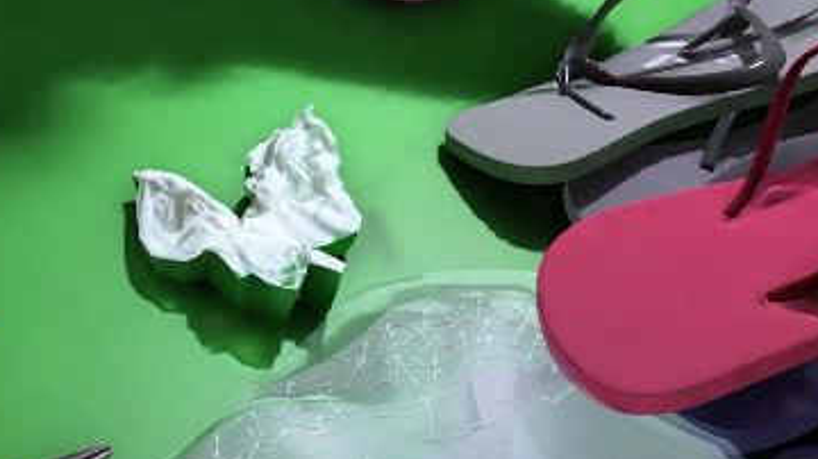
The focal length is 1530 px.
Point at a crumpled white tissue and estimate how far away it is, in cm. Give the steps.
Location: (289, 253)
Endpoints: (157, 270), (349, 196)
Apparent size = sqrt((349 - 157)^2 + (270 - 196)^2) = 206 px
Real size: about 6.8 cm
Depth = focal length * real size / apparent size = 1530 * 6.8 / 206 = 50.5 cm
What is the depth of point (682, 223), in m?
0.456
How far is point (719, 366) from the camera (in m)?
0.419
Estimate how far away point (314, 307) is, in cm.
47.4
